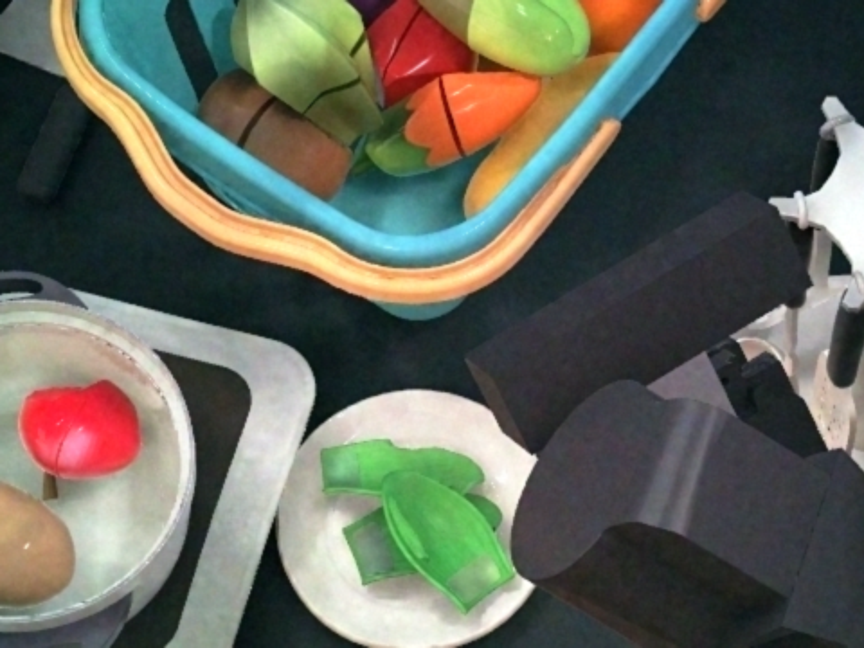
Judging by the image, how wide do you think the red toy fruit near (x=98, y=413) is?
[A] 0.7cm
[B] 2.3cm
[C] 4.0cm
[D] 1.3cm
[C] 4.0cm
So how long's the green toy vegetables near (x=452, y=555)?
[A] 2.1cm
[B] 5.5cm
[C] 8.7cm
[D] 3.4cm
[B] 5.5cm
